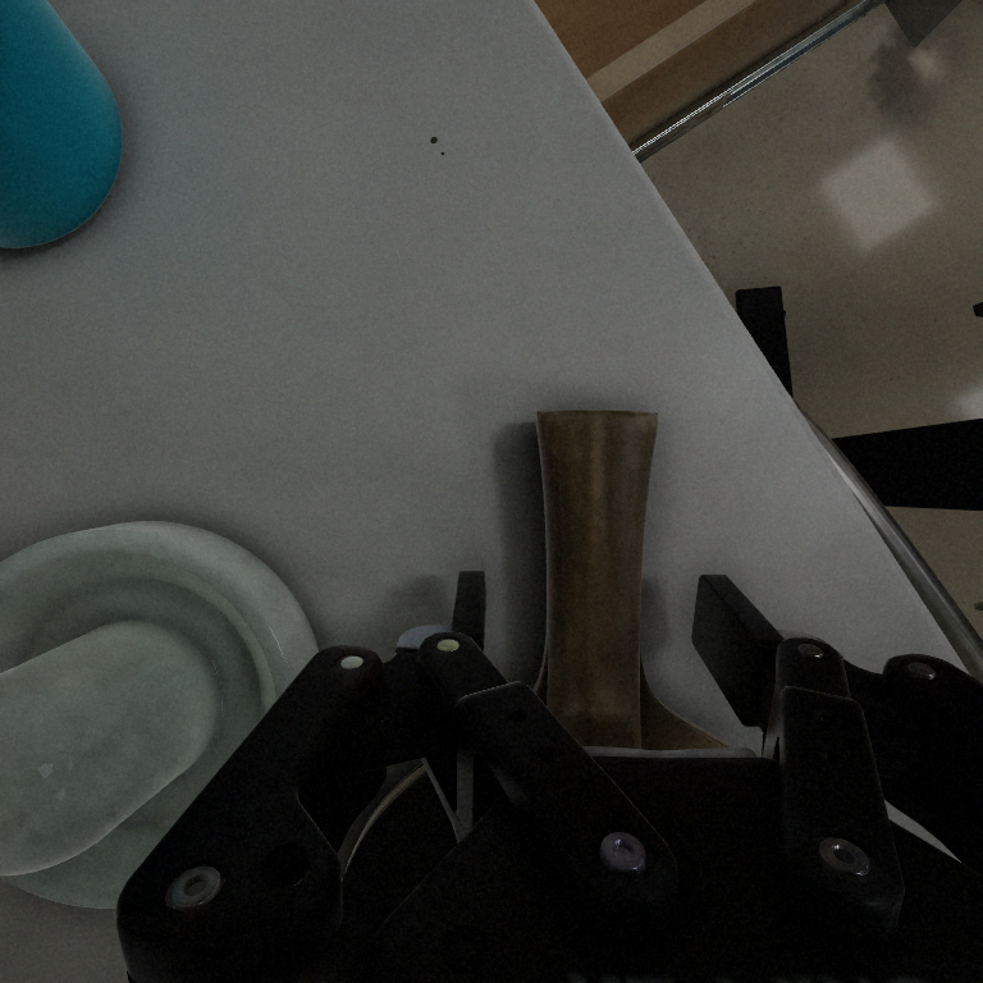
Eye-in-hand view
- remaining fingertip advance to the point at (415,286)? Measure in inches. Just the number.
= 1.4
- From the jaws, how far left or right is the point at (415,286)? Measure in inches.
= 2.0 to the left
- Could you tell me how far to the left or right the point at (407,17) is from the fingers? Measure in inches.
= 2.0 to the left
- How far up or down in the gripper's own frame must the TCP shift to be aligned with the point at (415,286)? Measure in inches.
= 3.4 up
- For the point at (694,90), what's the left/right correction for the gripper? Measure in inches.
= 3.0 to the right
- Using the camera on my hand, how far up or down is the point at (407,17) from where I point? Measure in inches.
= 6.4 up
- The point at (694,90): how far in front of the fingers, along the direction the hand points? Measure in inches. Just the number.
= 7.7
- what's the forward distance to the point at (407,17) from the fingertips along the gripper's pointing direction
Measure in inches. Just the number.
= 2.2
